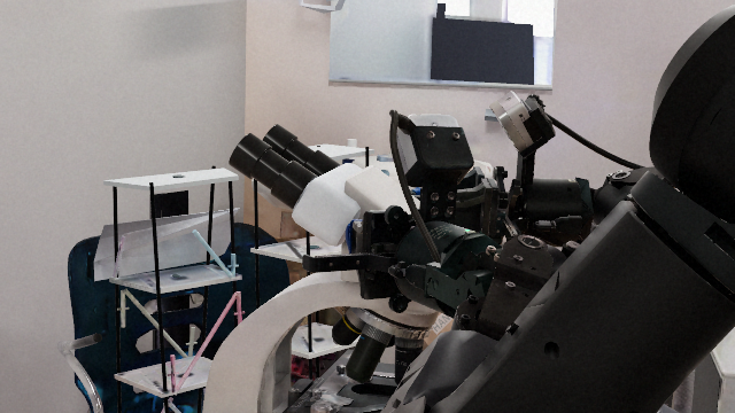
[request] What distance is pixel 672,165 from the camera at?
[reply] approx. 517 millimeters
[request] how far away is pixel 80,59 from the camera in this shot
[reply] approx. 2404 millimeters
[request] For my depth test, please say which of pixel 55,129 and pixel 247,411 is the farther object.
[reply] pixel 55,129
